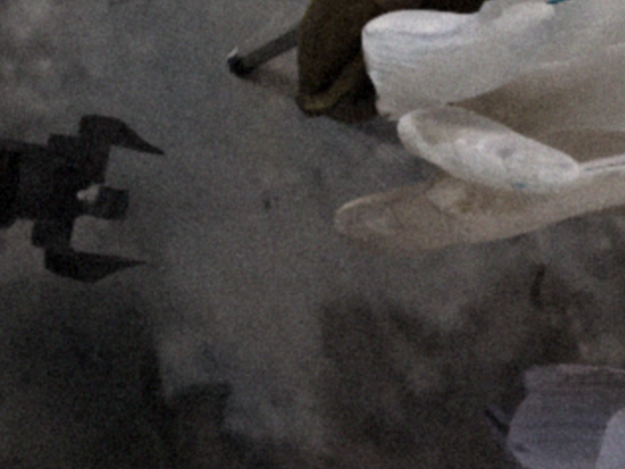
Q: camera to point (x=544, y=121) distance pls
A: 86.8 centimeters
Q: What is the depth value of point (x=493, y=210)?
A: 67.3 centimeters
Q: camera to point (x=442, y=228) distance pls
A: 80.0 centimeters
